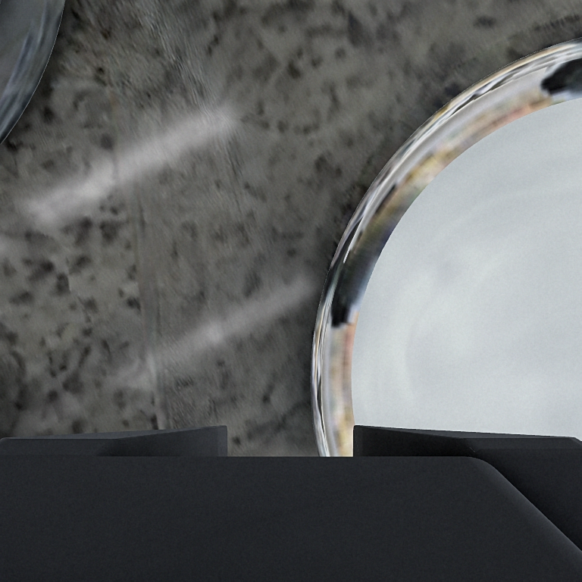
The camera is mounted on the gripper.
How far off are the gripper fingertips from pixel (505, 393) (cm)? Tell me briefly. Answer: Estimated at 13.7 centimetres.
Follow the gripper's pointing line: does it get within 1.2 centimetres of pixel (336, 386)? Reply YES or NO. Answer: NO.
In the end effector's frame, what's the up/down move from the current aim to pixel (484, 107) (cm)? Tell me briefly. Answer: Looks like 14.3 centimetres up.
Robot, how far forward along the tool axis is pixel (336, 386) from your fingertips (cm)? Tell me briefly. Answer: Around 7.5 centimetres to go.
